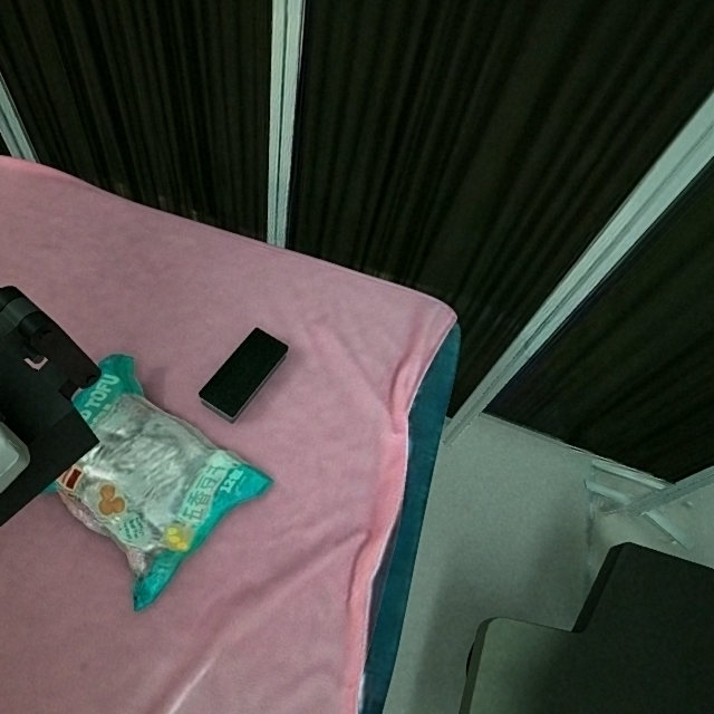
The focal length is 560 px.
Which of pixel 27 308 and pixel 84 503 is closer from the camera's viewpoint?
pixel 27 308

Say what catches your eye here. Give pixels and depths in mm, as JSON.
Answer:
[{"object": "black rectangular block", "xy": [244, 382], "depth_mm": 647}]

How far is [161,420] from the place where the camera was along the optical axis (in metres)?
0.610

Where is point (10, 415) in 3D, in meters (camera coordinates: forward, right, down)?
(0.134, -0.084, 0.014)

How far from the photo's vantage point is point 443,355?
0.743 m

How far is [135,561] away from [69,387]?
14.27 inches

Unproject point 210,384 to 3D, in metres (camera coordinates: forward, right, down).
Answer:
(0.639, -0.168, 0.031)

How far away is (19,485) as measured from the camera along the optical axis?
140 mm

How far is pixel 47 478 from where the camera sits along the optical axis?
0.149m

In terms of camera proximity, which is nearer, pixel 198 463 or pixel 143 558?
pixel 143 558

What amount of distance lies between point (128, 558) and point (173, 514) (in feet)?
0.197

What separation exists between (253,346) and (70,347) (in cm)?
44.0

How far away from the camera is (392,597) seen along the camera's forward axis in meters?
0.589

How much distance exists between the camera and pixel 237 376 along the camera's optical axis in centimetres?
64.8

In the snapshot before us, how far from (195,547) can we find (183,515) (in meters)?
0.037

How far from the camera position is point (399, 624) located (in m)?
0.579

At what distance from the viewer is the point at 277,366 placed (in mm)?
685
